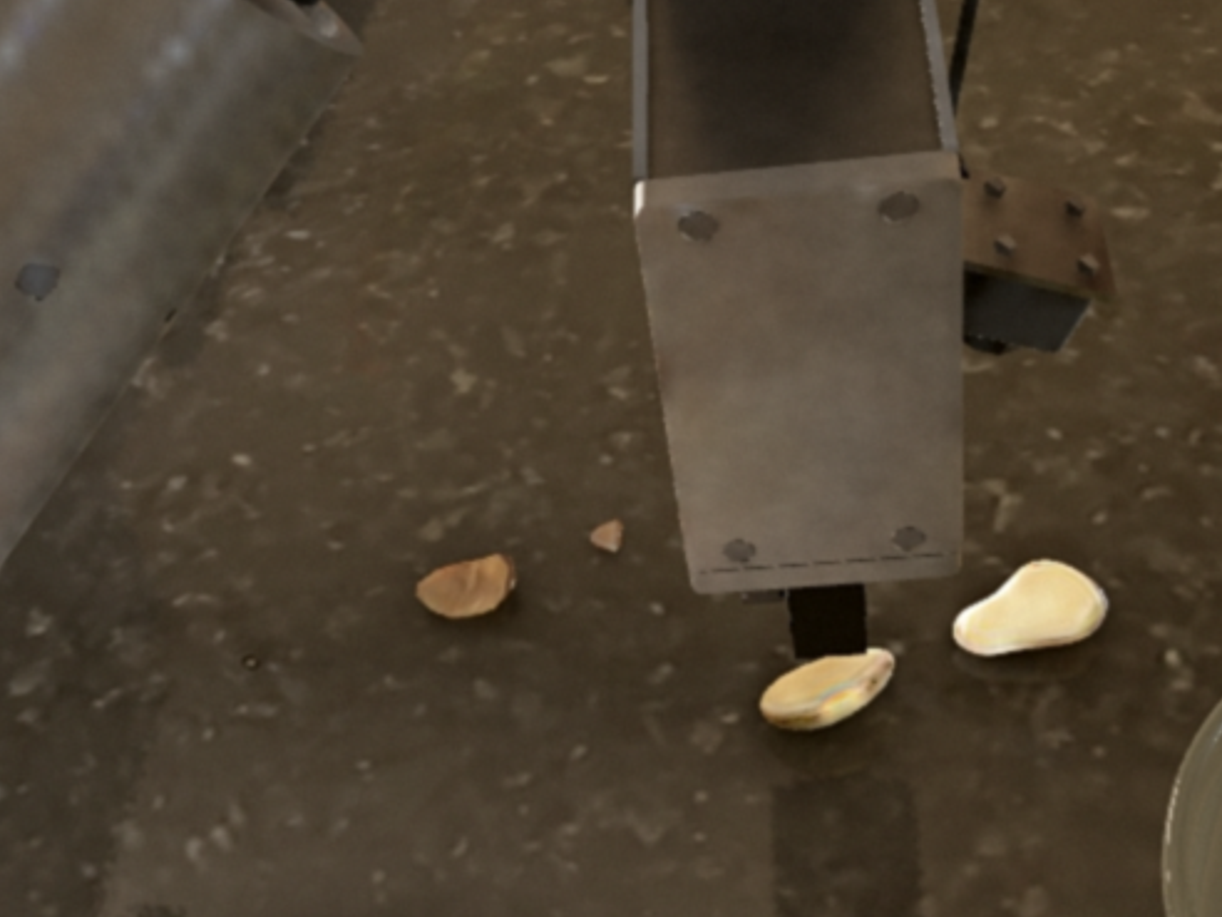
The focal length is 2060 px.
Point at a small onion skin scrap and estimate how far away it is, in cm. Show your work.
Position in the image: (497, 572)
Endpoints: (422, 601), (516, 577)
Size in the image = sqrt((516 - 422)^2 + (601 - 577)^2) = 97 px
Actual size: about 2.5 cm
Depth = focal length * actual size / size in the image = 2060 * 2.5 / 97 = 53.1 cm
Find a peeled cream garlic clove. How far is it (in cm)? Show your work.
Position in the image: (791, 694)
Endpoints: (762, 715), (894, 666)
Size in the image = sqrt((894 - 762)^2 + (715 - 666)^2) = 141 px
Actual size: about 3.2 cm
Depth = focal length * actual size / size in the image = 2060 * 3.2 / 141 = 46.8 cm
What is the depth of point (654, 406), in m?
0.56
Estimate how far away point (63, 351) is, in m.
0.22
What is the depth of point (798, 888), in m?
0.46
